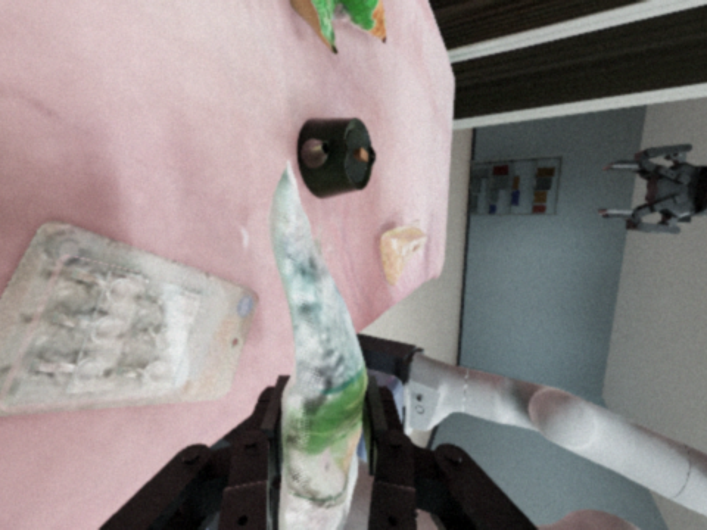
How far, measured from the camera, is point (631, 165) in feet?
1.633

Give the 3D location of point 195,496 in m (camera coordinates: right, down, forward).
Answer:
(-0.052, 0.075, 0.095)

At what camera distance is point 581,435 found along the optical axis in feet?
1.983

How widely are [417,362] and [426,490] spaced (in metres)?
0.762

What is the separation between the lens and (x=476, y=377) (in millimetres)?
774

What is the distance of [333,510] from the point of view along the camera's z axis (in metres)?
0.134

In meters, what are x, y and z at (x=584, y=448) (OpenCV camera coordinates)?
(0.449, 0.362, 0.621)

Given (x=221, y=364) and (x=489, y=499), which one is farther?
(x=221, y=364)

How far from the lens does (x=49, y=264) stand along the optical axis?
153 mm

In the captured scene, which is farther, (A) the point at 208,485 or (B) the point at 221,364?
(B) the point at 221,364

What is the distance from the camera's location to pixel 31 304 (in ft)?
0.485

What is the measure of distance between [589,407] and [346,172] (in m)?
0.699

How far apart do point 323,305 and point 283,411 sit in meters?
0.047

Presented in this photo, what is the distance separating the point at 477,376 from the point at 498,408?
0.080m

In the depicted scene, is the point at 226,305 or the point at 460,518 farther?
the point at 226,305

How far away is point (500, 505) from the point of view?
0.088m

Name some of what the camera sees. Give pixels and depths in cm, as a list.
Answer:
- black teapot (317, 172): 33.7 cm
- dark lid (357, 147): 35.6 cm

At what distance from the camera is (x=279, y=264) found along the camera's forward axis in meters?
0.114
